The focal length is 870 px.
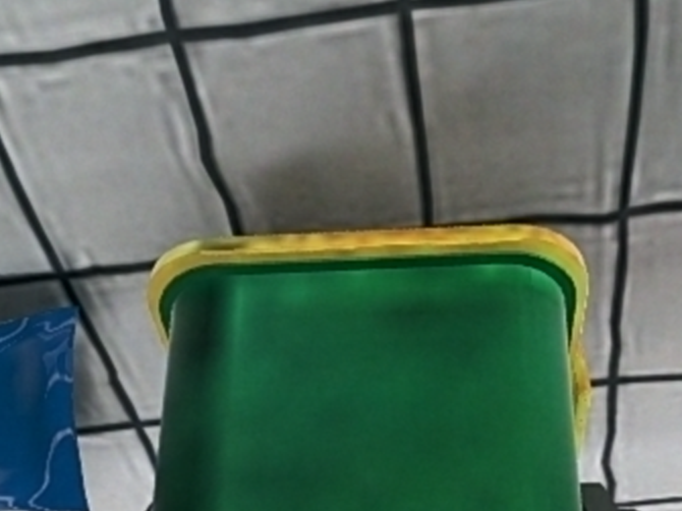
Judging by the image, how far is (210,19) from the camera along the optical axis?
0.148 metres

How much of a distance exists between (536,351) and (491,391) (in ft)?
0.034

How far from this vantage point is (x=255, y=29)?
149 millimetres

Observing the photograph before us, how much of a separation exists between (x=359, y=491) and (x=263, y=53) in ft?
0.251

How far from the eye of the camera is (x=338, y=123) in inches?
6.26

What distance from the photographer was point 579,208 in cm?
16.9

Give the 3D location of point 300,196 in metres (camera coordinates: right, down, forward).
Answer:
(-0.008, -0.011, 0.169)

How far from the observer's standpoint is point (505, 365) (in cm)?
12.5

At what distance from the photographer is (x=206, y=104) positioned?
0.515 ft

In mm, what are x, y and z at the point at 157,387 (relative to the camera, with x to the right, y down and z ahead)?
(-42, 31, 204)

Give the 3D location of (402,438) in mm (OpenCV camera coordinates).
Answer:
(9, 25, 119)

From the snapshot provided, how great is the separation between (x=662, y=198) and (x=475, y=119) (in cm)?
4.1

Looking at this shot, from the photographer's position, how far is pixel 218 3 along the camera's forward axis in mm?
146

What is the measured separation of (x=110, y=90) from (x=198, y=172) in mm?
21

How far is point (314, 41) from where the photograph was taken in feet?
0.490

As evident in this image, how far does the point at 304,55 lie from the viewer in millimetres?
151
